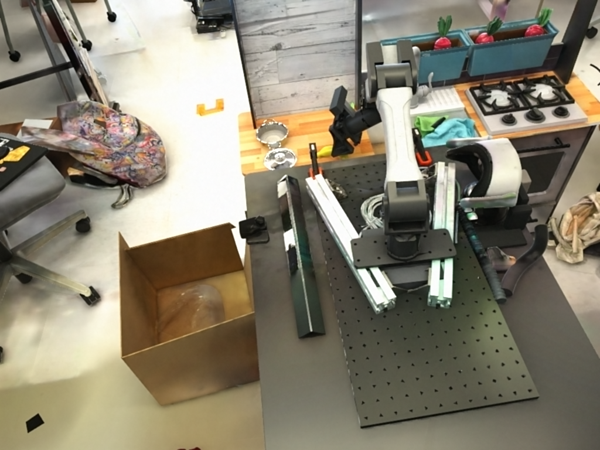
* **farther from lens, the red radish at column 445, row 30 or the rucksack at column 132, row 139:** rucksack
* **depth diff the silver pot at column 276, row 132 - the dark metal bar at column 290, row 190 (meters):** 0.38
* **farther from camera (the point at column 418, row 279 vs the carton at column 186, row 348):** carton at column 186, row 348
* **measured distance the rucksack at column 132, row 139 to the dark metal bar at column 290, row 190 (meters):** 1.38
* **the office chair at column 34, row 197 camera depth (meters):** 1.56
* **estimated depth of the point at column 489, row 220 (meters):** 1.05
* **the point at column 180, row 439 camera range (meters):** 1.51
